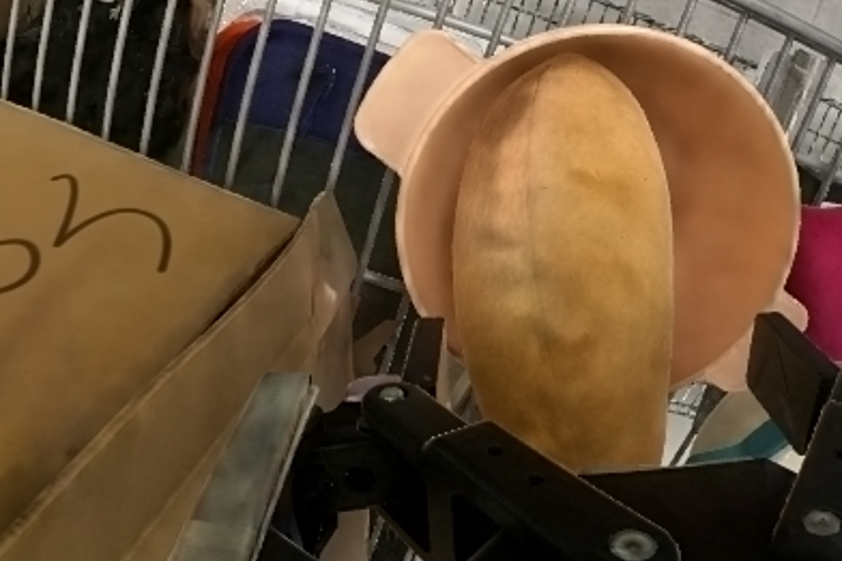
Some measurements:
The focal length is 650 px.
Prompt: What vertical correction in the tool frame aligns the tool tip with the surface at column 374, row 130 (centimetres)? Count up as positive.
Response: +5.4

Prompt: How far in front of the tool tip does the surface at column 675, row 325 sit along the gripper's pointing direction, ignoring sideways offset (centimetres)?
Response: 4.6

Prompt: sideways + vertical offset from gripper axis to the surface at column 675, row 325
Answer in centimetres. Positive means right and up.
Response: +3.7, -1.8

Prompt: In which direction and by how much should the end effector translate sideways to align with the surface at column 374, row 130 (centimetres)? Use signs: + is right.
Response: -6.0

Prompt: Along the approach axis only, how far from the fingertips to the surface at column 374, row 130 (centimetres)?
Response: 1.7

